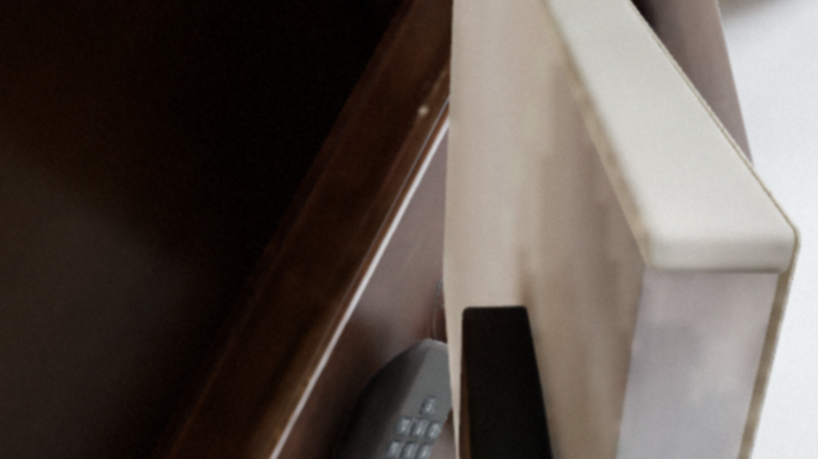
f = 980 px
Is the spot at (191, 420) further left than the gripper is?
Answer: yes
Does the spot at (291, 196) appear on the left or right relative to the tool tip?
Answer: left
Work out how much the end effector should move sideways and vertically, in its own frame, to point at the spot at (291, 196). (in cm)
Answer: 7.9cm left; 18.1cm down
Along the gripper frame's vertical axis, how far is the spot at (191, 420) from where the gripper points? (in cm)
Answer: 15.6cm down
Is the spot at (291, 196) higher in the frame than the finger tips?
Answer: yes
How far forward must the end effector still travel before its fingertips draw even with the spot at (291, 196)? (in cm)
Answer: roughly 36.4cm
